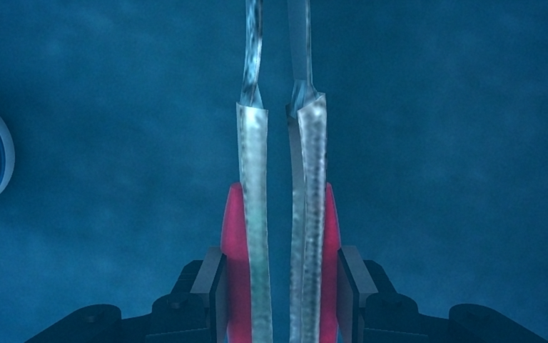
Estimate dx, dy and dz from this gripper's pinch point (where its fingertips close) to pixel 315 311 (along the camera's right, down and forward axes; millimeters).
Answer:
(10, 9, -5)

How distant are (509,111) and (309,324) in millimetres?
125

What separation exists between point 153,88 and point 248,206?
83mm

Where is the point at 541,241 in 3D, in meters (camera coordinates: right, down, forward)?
(0.121, 0.031, 0.205)

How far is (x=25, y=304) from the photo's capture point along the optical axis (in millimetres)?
211

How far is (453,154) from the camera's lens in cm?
19.7

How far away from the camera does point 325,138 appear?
0.438 feet

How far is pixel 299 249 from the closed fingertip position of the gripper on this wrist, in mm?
17

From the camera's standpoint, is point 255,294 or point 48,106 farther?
point 48,106

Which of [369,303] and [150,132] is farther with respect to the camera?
[150,132]

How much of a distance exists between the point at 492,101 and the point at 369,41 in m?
0.06

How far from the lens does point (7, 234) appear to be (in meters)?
0.20

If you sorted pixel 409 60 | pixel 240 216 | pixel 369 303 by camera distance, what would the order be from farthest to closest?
pixel 409 60 > pixel 240 216 > pixel 369 303

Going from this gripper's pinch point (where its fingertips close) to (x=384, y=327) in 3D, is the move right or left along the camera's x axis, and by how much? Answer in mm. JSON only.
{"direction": "right", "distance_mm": 21}

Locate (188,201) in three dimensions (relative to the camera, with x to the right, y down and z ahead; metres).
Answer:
(-0.038, 0.013, 0.201)

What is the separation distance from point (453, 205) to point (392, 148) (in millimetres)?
38

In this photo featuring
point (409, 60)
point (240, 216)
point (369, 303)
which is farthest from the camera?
point (409, 60)

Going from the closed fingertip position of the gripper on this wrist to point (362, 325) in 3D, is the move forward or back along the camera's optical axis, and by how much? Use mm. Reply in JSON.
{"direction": "back", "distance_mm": 37}

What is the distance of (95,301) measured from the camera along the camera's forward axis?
21.1 cm

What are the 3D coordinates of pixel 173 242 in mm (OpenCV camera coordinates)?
(-45, 32, 205)

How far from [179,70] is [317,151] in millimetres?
84

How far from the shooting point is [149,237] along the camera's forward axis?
20.4 cm

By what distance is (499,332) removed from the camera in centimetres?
9.6

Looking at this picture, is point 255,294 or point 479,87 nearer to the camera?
point 255,294

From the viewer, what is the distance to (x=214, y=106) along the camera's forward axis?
192mm

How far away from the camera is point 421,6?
18.4cm

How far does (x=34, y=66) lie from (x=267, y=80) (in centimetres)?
9.7
